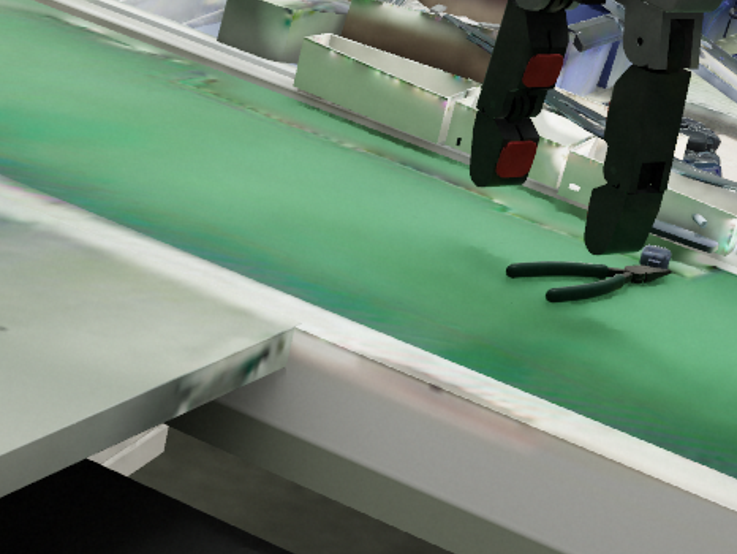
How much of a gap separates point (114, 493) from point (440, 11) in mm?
738

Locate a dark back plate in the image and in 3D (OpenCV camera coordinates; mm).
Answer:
(733, 79), at (340, -184, 2501)

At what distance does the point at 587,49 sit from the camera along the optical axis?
7.952 ft

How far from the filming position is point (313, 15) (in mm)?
2366

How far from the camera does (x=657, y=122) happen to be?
6.187ft

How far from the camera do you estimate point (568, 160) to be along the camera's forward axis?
2175 mm

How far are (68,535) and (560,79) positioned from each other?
856 mm

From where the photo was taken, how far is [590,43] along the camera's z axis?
2424 millimetres

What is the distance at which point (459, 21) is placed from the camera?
229.4cm

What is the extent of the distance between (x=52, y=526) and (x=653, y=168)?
50.3 cm

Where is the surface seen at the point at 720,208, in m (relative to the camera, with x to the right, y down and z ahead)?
(0.290, -0.057, 2.206)

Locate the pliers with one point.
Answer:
(646,273)

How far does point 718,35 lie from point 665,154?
3.118 feet

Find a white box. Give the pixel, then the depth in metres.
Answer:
(374, 73), 2.262 metres

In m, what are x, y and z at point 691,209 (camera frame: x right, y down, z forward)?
(0.258, -0.054, 2.136)

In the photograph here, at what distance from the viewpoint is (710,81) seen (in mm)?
2471

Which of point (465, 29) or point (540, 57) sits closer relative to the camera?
point (540, 57)

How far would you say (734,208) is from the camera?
220.1 cm
